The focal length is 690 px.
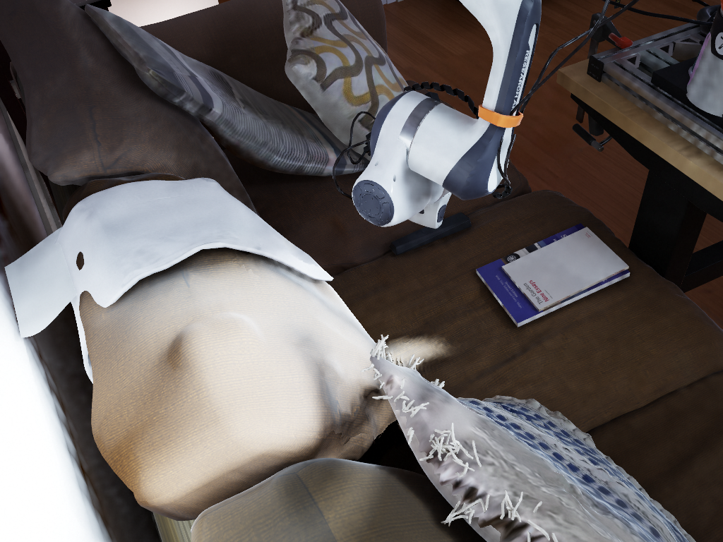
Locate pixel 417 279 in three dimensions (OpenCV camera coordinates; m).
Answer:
(0.109, 0.016, 1.328)

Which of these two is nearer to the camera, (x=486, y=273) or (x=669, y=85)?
(x=669, y=85)

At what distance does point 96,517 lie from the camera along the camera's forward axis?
0.818 metres

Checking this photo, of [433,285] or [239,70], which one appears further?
[239,70]

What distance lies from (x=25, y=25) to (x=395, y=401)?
42.03 inches

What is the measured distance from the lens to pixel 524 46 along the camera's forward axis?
2.629 ft

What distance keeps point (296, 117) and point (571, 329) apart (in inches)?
30.66

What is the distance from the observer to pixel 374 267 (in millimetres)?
1376

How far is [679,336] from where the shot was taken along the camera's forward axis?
115.9cm

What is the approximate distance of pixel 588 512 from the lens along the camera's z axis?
2.199 ft

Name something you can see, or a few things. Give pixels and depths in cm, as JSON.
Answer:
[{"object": "dark remote", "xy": [460, 218], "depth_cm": 141.9}, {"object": "grey striped pillow", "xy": [302, 145], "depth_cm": 147.4}, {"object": "white cloth", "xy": [157, 217], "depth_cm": 92.4}, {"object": "thin white rectangular slab", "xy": [577, 271], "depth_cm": 124.4}, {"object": "purple guidebook", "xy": [512, 305], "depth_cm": 122.9}]

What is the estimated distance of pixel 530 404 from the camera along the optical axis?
39.84 inches

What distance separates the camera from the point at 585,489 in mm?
749

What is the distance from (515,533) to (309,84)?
0.902 metres

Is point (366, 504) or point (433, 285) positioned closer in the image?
point (366, 504)

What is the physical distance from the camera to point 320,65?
4.182 ft

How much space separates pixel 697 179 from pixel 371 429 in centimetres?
68.8

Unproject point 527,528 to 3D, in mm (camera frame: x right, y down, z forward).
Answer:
(153, 236, 630)
